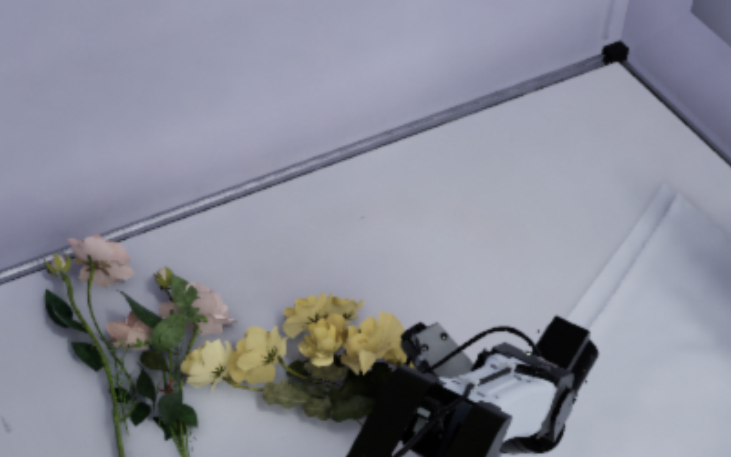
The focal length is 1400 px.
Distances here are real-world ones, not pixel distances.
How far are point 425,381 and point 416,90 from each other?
0.844 meters

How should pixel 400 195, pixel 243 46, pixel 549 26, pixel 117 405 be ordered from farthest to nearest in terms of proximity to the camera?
pixel 549 26
pixel 400 195
pixel 243 46
pixel 117 405

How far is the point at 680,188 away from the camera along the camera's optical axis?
1.765 m

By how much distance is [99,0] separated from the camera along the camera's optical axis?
57.42 inches

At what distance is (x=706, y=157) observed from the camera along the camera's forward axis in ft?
5.936

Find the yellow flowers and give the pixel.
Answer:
[232, 363]

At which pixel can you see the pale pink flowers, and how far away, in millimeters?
(148, 328), 1521 millimeters

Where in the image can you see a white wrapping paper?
(673, 416)

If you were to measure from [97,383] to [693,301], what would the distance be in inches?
26.95

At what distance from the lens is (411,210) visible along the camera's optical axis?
1.717m

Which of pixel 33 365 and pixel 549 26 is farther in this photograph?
pixel 549 26

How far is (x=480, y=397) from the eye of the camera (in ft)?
3.372

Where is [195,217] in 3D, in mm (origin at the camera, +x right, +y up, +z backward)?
(-204, 13, -1694)

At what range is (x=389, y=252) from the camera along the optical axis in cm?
166.5

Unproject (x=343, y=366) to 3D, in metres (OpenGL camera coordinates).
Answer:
(-0.023, -0.148, -1.491)

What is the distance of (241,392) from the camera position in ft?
4.947

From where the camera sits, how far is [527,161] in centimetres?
179.0

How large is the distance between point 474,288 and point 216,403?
337 millimetres

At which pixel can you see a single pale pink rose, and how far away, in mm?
[101, 268], 1582 mm

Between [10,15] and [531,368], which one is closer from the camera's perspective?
[531,368]

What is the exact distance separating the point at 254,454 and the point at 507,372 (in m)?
0.422
